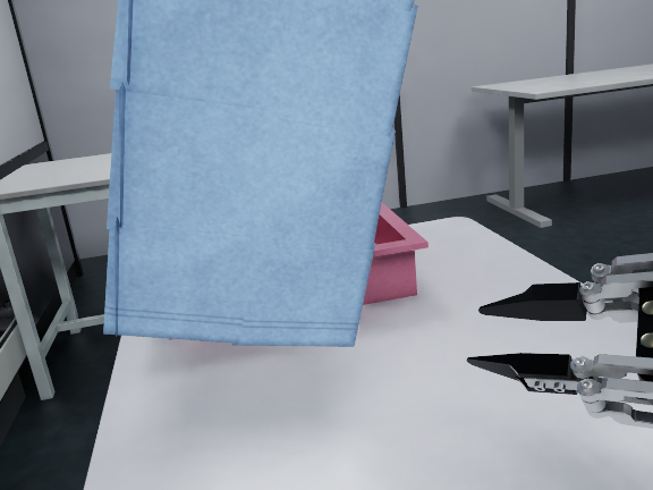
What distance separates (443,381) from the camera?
58.4cm

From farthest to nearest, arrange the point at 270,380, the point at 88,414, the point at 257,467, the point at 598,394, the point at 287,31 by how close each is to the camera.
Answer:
1. the point at 88,414
2. the point at 270,380
3. the point at 257,467
4. the point at 287,31
5. the point at 598,394

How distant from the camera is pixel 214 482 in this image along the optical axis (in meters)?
0.483

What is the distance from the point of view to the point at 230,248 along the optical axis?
365mm

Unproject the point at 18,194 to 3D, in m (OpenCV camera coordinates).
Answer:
(-0.955, -0.157, 1.859)

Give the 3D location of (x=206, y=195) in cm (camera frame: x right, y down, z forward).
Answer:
(-7.1, -2.9, 35.2)

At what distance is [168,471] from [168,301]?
0.683ft

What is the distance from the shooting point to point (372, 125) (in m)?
0.364

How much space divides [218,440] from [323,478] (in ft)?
0.373

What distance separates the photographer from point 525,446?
0.482m

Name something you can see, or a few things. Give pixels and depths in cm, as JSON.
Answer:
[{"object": "shirt", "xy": [285, 152], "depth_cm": 35.4}, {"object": "table", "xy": [59, 182], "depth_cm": 193.9}]

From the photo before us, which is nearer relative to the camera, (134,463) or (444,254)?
(134,463)

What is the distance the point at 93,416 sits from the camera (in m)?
1.957

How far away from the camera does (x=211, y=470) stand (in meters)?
0.498

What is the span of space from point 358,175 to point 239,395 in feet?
1.054

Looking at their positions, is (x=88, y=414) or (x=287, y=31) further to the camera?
(x=88, y=414)

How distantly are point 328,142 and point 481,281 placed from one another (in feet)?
1.649

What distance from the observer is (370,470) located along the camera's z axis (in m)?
0.476
